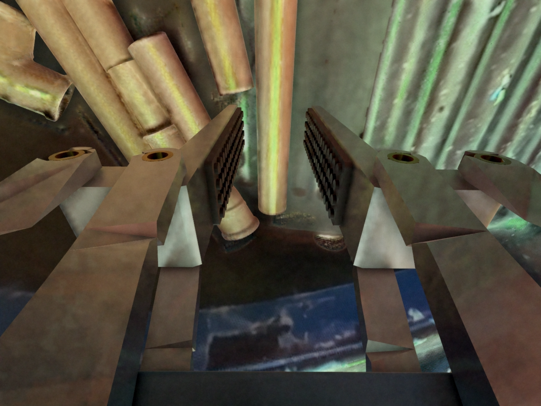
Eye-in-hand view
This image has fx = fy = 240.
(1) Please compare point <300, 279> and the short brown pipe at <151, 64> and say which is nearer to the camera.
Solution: the short brown pipe at <151, 64>
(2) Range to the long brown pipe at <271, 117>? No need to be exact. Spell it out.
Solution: five inches
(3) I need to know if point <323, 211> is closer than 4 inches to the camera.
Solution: no
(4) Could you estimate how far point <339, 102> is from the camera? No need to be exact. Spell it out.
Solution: six inches
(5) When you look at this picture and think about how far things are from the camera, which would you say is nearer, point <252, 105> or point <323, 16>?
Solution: point <323, 16>
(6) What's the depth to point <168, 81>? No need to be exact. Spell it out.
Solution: five inches
